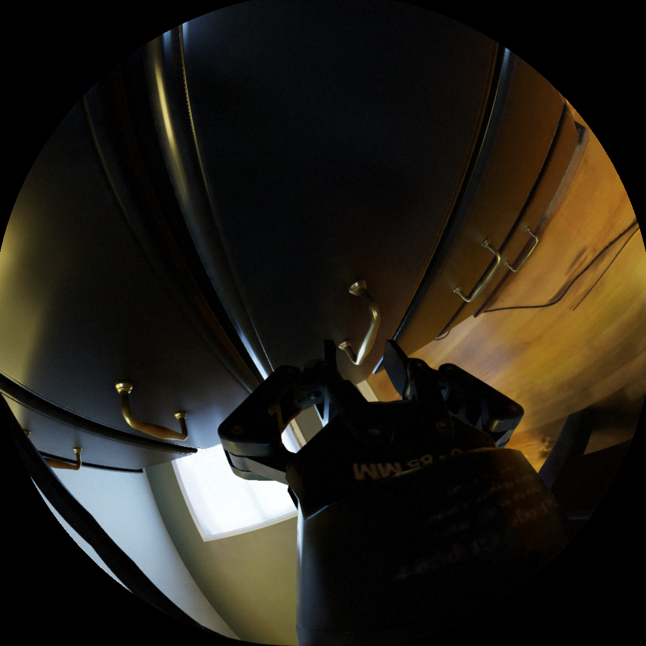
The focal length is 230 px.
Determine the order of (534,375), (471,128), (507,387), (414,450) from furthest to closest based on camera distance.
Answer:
1. (507,387)
2. (534,375)
3. (471,128)
4. (414,450)

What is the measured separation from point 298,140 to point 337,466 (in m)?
0.12

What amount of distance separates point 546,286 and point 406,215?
64.6 cm

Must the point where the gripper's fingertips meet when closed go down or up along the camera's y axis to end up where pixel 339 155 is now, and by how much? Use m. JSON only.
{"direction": "up", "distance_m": 0.098}

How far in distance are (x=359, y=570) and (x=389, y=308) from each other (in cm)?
23.8

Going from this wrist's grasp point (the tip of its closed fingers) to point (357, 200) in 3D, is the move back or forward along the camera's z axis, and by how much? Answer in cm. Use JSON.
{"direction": "back", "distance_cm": 5.8}

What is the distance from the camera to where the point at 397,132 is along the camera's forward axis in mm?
83

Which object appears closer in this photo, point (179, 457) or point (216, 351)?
point (216, 351)

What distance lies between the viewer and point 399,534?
0.082 feet

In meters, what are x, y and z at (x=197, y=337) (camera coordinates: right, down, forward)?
(-0.083, 0.009, 0.135)

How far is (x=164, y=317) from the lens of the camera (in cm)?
10.8

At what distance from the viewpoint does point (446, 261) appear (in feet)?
0.73

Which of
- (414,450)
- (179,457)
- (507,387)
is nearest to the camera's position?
(414,450)

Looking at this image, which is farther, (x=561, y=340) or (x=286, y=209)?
(x=561, y=340)

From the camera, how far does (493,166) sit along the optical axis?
0.414 ft

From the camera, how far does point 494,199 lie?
16.6 cm

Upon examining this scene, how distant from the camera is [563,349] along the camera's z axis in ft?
1.32

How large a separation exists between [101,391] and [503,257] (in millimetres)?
592

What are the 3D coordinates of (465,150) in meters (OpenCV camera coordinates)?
(0.100, -0.121, 0.105)

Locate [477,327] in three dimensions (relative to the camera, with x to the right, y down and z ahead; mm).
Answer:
(594, 18, 735)

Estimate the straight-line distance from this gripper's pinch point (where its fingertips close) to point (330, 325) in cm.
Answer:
4.7

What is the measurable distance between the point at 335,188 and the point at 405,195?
5.3 cm

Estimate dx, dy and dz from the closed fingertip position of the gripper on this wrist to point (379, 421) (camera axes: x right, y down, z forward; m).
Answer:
(-0.007, 0.014, -0.097)

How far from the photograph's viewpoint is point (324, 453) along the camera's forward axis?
0.07 meters

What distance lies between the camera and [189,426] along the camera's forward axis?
247mm

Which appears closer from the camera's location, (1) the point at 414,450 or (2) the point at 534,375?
(1) the point at 414,450

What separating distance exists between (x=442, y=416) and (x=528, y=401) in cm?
90.0
